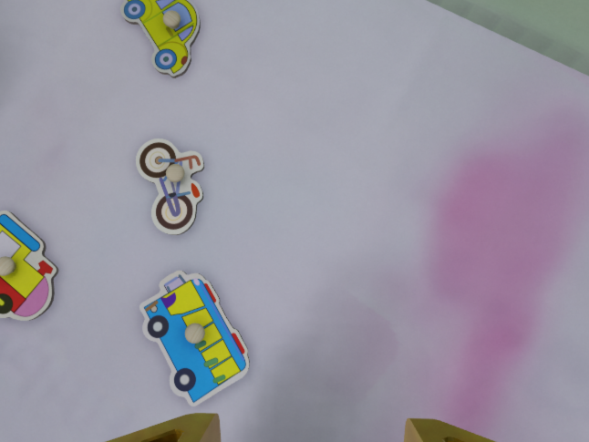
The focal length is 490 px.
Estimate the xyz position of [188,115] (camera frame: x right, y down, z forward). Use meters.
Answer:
(-0.077, -0.077, 0.352)

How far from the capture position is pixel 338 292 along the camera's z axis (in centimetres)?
33.1

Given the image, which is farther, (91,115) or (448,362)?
(91,115)

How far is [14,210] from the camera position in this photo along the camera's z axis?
0.342 meters

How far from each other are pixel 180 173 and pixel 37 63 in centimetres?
14.4

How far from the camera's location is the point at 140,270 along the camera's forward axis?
335 mm

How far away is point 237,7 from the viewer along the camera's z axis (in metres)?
0.366

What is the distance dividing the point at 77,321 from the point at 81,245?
51 mm

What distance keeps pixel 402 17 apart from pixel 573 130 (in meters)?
0.149

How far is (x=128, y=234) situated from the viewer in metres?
0.339

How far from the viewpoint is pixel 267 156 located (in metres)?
0.347

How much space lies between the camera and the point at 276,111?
0.352m

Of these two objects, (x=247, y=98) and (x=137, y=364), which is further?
(x=247, y=98)

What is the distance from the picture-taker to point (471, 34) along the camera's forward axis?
0.361 metres

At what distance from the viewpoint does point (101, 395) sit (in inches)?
12.67

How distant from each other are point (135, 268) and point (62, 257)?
0.168 feet

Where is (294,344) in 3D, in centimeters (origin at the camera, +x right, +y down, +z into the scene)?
(0.0, 8.1, 32.6)

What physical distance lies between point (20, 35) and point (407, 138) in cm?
29.8

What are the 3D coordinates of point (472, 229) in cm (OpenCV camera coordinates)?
(12.3, 0.6, 33.7)

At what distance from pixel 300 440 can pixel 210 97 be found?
0.242 meters
